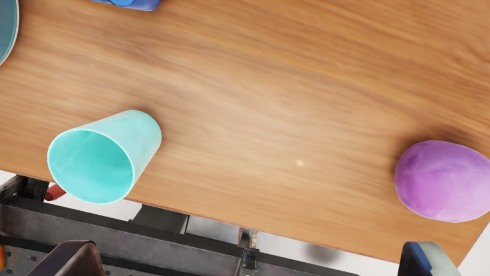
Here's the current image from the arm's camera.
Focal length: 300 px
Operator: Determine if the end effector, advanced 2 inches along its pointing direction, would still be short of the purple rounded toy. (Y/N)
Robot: Y.
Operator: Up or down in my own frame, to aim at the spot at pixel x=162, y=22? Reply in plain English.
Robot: That's a move up.
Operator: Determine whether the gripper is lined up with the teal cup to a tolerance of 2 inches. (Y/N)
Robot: N.
